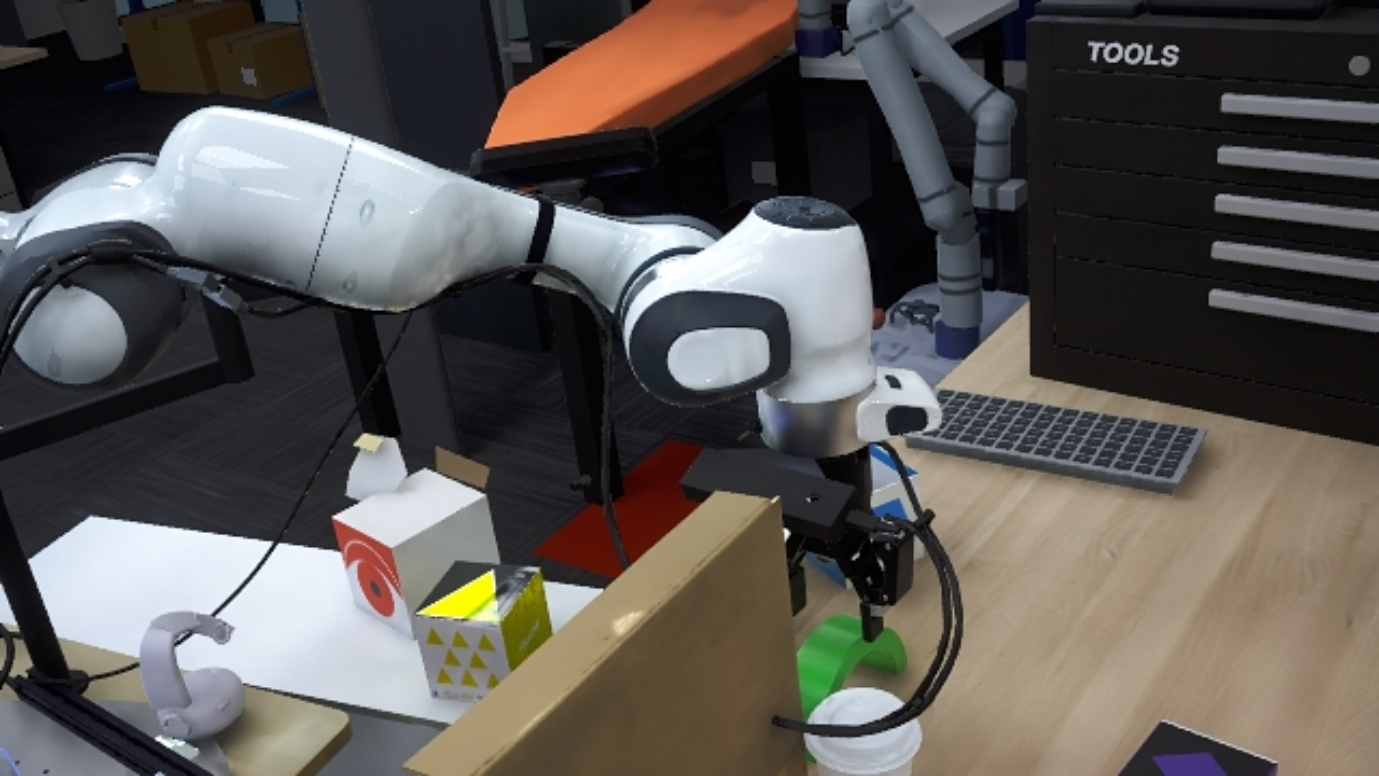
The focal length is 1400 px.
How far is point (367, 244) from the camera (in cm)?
89.0
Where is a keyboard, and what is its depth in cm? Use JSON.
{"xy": [1089, 453], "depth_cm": 144.0}
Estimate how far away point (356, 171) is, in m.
0.89
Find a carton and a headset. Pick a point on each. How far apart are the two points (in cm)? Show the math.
Carton: pixel (378, 555), depth ~ 175.1 cm
Headset: pixel (184, 716), depth ~ 133.6 cm
Gap in the image plane ~ 14.0 cm
Depth gap = 175.1 - 133.6 = 41.5 cm
Straight-line distance = sqrt(gap in the image plane**2 + depth gap**2) = sqrt(14.0**2 + 41.5**2) = 43.8 cm
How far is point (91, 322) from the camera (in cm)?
83.8
